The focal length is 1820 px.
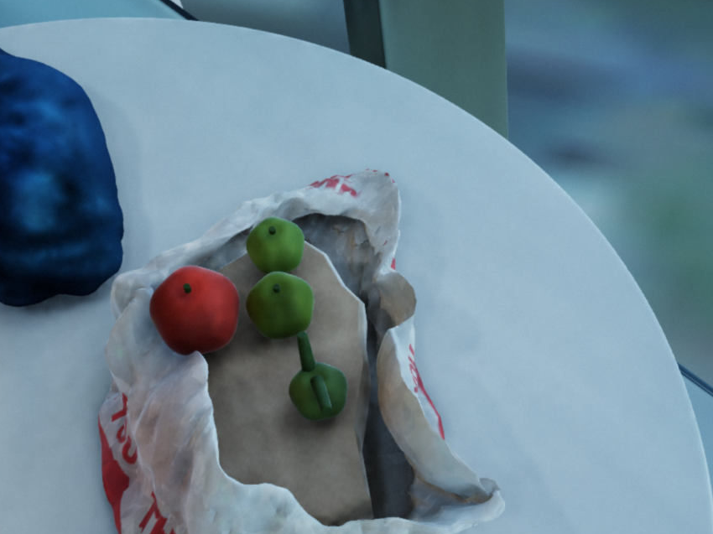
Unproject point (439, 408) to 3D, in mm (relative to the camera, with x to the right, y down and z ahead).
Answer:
(63, 108, 1379)

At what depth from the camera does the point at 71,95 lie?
1.51 metres

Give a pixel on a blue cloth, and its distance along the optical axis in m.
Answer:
(14,200), 1.448 m

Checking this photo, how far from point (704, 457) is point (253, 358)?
340mm

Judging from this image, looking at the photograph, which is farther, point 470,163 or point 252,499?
point 470,163

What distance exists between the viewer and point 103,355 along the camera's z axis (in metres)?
1.43

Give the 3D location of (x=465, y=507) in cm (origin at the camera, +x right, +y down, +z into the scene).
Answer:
(7.6, 16.7, 125.7)

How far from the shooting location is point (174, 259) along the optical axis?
1.37 meters

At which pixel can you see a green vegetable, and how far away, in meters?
(322,401), 1.257 meters

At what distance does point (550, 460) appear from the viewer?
1.35m

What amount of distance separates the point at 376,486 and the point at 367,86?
0.39 metres

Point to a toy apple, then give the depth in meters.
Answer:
(273, 318), 1.313 meters

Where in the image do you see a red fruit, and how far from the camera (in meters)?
[208, 306], 1.301 meters

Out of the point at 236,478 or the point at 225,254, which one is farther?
the point at 225,254

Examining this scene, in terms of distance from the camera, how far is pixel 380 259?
1.41 meters

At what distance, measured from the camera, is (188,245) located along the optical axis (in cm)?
139.0

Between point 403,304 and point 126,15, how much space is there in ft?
4.53

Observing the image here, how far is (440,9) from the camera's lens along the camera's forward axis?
6.160ft

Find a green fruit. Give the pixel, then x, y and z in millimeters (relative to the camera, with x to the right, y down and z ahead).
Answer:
(283,256), at (-55, -8, 1351)

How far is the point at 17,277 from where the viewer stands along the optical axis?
4.703ft

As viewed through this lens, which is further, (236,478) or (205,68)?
(205,68)

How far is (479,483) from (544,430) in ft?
0.43
